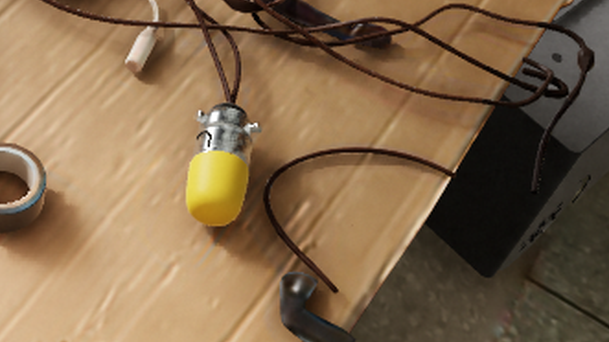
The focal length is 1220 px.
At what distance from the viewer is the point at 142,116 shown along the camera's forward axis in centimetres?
63.5

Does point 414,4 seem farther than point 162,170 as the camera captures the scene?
Yes

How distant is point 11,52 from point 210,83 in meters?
0.108

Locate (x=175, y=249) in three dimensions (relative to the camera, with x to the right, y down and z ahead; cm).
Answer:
(-6.3, 3.8, 59.4)

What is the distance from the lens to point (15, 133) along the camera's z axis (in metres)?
0.609

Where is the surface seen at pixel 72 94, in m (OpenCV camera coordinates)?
(-0.121, -0.040, 0.632)

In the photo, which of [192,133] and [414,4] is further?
[414,4]

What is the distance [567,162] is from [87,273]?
0.733 meters

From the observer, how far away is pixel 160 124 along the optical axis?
63.5cm

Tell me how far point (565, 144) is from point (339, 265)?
0.639 m

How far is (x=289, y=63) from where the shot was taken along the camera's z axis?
0.682 m

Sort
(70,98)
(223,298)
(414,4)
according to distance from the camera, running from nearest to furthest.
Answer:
(223,298), (70,98), (414,4)

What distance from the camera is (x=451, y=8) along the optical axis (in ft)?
2.386

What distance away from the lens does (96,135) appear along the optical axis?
0.621 meters

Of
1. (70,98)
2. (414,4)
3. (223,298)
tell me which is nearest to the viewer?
(223,298)

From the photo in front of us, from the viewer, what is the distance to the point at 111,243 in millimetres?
587

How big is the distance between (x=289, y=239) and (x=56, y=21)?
0.180 meters

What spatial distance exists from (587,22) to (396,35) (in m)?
0.651

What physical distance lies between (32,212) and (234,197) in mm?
97

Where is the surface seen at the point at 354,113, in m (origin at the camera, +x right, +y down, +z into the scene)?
(0.027, -0.032, 0.673)

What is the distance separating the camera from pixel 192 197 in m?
0.587

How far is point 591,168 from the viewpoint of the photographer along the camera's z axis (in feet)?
4.452
